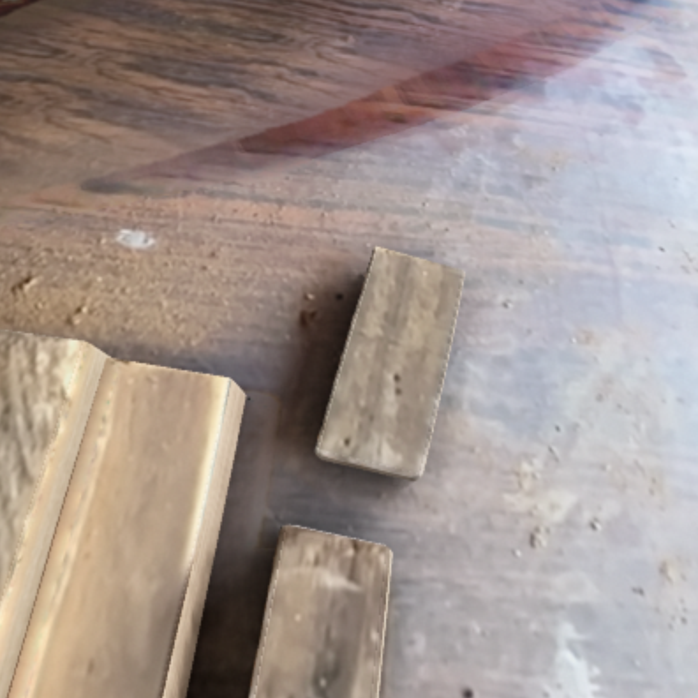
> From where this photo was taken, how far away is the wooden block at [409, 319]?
approx. 0.113 m
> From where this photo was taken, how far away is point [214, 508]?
approx. 0.107 m
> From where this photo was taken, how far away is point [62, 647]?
approx. 0.097 m
